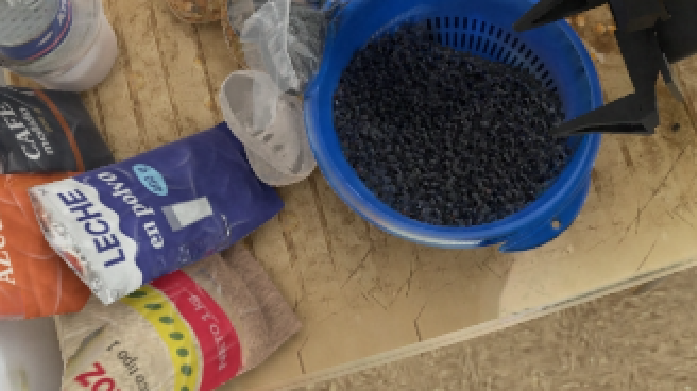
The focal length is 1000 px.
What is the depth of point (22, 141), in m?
0.895
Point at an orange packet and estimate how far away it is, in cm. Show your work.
Pixel: (13, 273)
Endpoints: (14, 174), (25, 318)
Size in pixels = sqrt((25 - 14)^2 + (318 - 174)^2) = 144 px
Real size: about 12.9 cm
Depth = focal length * real size / size in pixels = 1000 * 12.9 / 144 = 89.6 cm
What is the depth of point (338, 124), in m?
0.916
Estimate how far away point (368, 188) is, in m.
0.896
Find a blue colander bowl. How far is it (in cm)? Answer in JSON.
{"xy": [474, 26], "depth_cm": 95.9}
